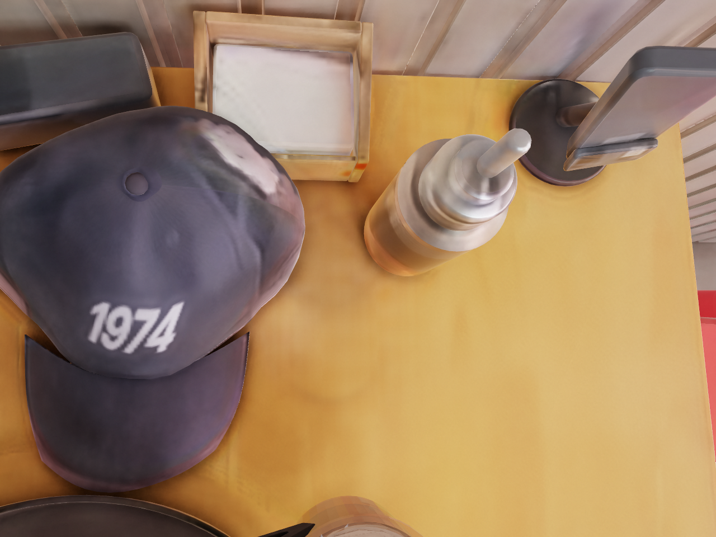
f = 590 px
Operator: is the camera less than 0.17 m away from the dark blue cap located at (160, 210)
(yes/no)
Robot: no
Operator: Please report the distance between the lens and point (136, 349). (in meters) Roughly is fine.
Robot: around 0.36 m
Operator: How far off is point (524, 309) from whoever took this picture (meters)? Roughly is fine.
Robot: around 0.47 m
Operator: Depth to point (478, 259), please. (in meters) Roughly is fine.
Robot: around 0.47 m
